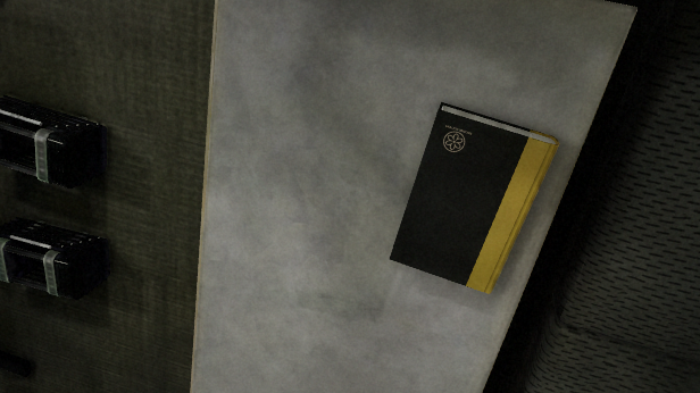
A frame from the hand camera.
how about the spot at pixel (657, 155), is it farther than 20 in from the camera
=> yes
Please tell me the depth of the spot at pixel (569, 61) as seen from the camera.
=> 27.1 in
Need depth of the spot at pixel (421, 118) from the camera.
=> 30.0 in
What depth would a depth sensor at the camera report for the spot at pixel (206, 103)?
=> 52.7 in
